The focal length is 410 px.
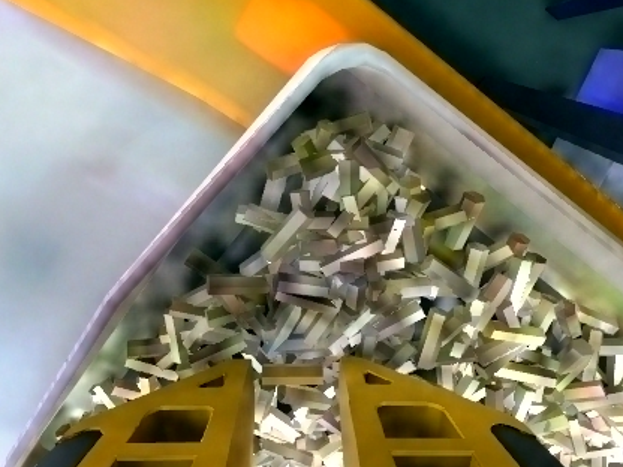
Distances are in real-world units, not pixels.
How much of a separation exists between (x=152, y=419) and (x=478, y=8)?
876 millimetres

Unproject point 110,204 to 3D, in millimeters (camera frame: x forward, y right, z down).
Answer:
(89, -45, -7)

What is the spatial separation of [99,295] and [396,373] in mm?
72

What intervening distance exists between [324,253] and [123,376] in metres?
0.069

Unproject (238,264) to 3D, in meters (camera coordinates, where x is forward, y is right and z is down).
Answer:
(0.092, -0.017, 0.007)

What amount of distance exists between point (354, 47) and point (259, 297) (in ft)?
0.201

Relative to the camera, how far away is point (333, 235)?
80 millimetres

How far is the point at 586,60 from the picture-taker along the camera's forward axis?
810 millimetres

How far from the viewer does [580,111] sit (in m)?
0.550

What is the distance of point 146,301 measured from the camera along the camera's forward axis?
99mm

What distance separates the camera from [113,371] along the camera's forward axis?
4.30 inches

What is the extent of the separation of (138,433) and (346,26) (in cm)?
7.9

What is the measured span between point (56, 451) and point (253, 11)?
0.078 meters

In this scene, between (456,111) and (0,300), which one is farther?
(0,300)

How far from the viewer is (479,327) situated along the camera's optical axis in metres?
0.094

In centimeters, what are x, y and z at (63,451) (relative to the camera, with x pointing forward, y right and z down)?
(5.7, -3.5, 3.0)

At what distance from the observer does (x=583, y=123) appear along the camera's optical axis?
1.756 feet

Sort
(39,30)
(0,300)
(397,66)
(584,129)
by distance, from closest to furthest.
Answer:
(397,66)
(39,30)
(0,300)
(584,129)

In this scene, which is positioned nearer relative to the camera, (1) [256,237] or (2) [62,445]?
(2) [62,445]

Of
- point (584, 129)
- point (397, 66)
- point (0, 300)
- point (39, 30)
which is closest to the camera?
point (397, 66)

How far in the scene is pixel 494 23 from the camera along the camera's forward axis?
0.763 meters

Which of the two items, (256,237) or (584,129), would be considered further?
(584,129)

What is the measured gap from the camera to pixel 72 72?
0.076 metres
